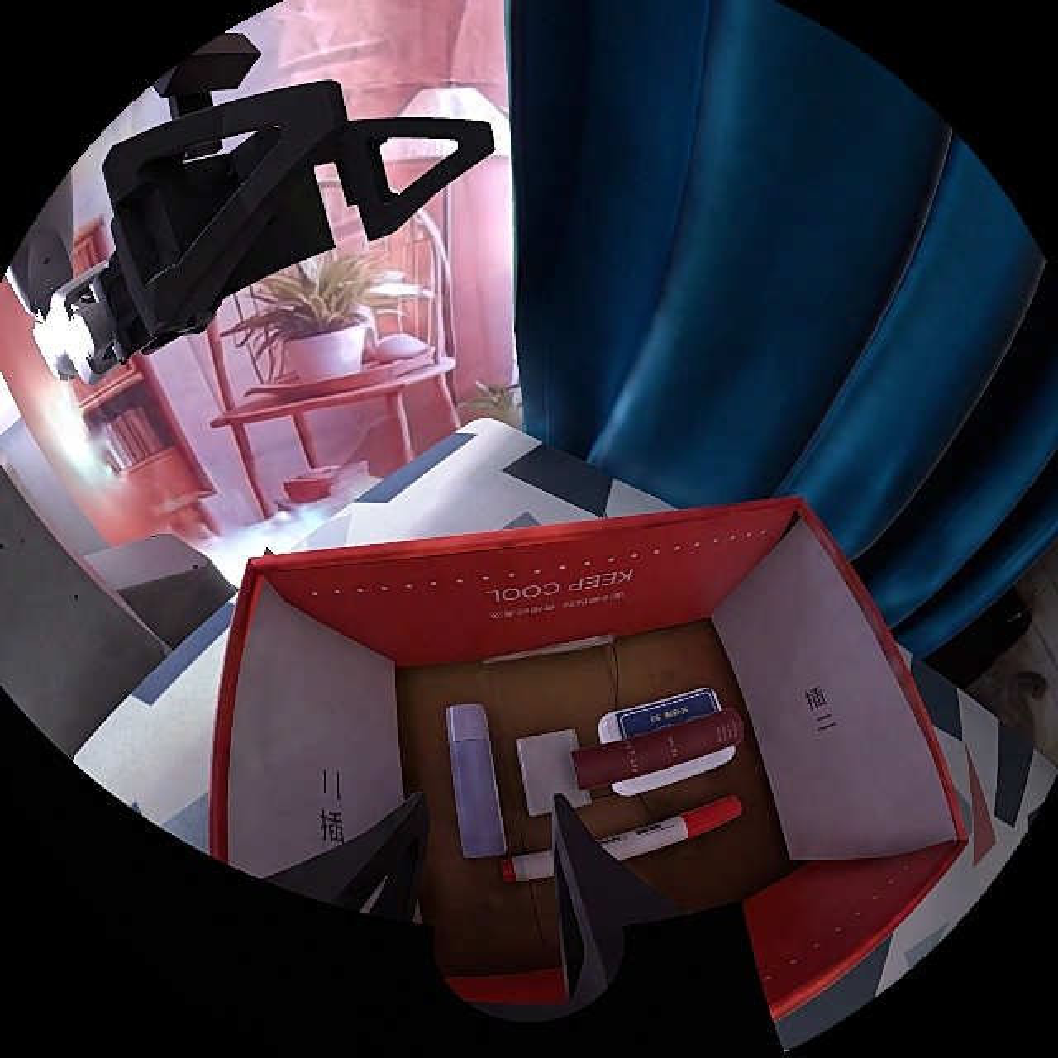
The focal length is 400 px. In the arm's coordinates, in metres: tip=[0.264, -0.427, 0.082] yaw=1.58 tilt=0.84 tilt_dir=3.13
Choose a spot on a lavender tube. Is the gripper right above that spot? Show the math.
Lavender tube: pixel (468, 762)
Spot straight below the gripper: (502, 813)
Gap right in the image ≈ -0.017 m
Gap up in the image ≈ 0.025 m
Image right, in the arm's axes = (cos(yaw), sin(yaw)) = (cos(1.58), sin(1.58)) = (-0.009, 1.000)
Image up, in the arm's axes = (-sin(yaw), cos(yaw)) = (-1.000, -0.009)
Move = gap right · image right + gap up · image up = -0.017 · (-0.009, 1.000) + 0.025 · (-1.000, -0.009) = (-0.025, -0.017) m
New position = tip + move = (0.264, -0.427) + (-0.025, -0.017) = (0.239, -0.444) m
Length of the move = √((-0.025)² + (-0.017)²) = 0.030 m
Lined up (within 0.02 m)? 0.030 ≥ 0.02, so no
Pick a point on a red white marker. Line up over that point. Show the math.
Red white marker: pixel (655, 834)
Spot straight below the gripper: (502, 813)
Gap right in the image ≈ 0.083 m
Gap up in the image ≈ -0.018 m
Image right, in the arm's axes = (cos(yaw), sin(yaw)) = (cos(1.58), sin(1.58)) = (-0.009, 1.000)
Image up, in the arm's axes = (-sin(yaw), cos(yaw)) = (-1.000, -0.009)
Move = gap right · image right + gap up · image up = 0.083 · (-0.009, 1.000) + (-0.018) · (-1.000, -0.009) = (0.017, 0.083) m
New position = tip + move = (0.264, -0.427) + (0.017, 0.083) = (0.281, -0.344) m
Length of the move = √(0.017² + 0.083²) = 0.085 m
Already lined up (within 0.02 m)? 0.085 ≥ 0.02, so no
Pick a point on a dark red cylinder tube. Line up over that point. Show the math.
Dark red cylinder tube: pixel (635, 751)
Spot straight below the gripper: (502, 813)
Gap right in the image ≈ 0.066 m
Gap up in the image ≈ 0.028 m
Image right, in the arm's axes = (cos(yaw), sin(yaw)) = (cos(1.58), sin(1.58)) = (-0.009, 1.000)
Image up, in the arm's axes = (-sin(yaw), cos(yaw)) = (-1.000, -0.009)
Move = gap right · image right + gap up · image up = 0.066 · (-0.009, 1.000) + 0.028 · (-1.000, -0.009) = (-0.029, 0.066) m
New position = tip + move = (0.264, -0.427) + (-0.029, 0.066) = (0.235, -0.361) m
Length of the move = √((-0.029)² + 0.066²) = 0.072 m
Already lined up (within 0.02 m)? 0.072 ≥ 0.02, so no
